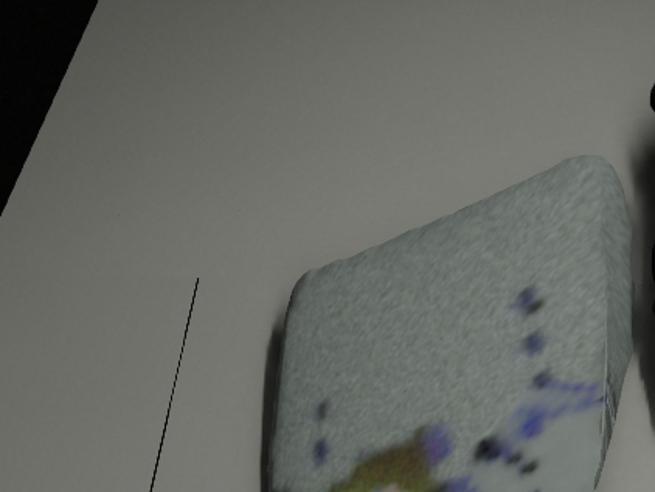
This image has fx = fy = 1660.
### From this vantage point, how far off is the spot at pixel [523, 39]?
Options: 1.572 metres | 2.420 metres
1.572 metres

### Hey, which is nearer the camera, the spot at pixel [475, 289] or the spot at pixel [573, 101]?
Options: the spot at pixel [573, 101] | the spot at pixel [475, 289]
the spot at pixel [475, 289]

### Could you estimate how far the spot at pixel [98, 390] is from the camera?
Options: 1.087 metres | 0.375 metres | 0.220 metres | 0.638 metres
1.087 metres

